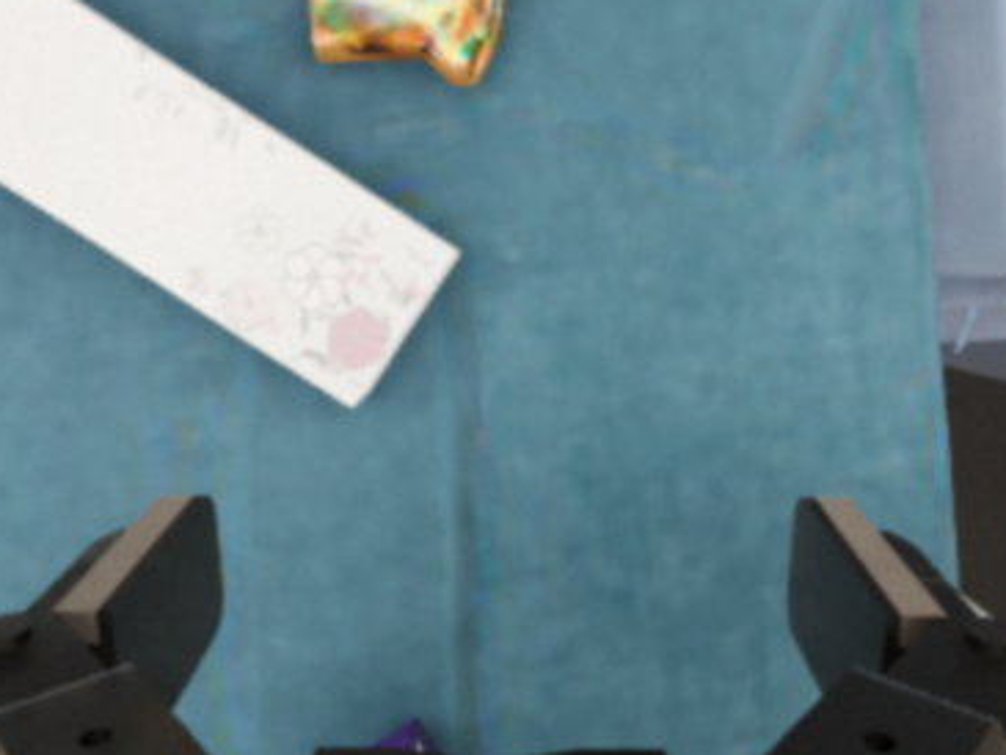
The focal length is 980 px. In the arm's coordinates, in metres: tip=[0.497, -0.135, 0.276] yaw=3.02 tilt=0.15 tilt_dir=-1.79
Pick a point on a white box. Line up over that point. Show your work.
White box: at (243, 205)
Where the gripper would land: (508, 380)
Gap right in the picture ≈ -0.081 m
Gap up in the picture ≈ 0.059 m
Picture right, in the arm's axes = (cos(yaw), sin(yaw)) = (cos(3.02), sin(3.02)) = (-0.993, 0.121)
Picture up, in the arm's axes = (-sin(yaw), cos(yaw)) = (-0.121, -0.993)
Move = gap right * picture right + gap up * picture up = -0.081 * (-0.993, 0.121) + 0.059 * (-0.121, -0.993) = (0.073, -0.068) m
Goal = tip + move = (0.497, -0.135) + (0.073, -0.068) = (0.570, -0.203) m
Length of the move = sqrt(0.073^2 + (-0.068)^2) = 0.100 m
Lined up before moving (within 0.02 m)? 0.100 >= 0.02, so no
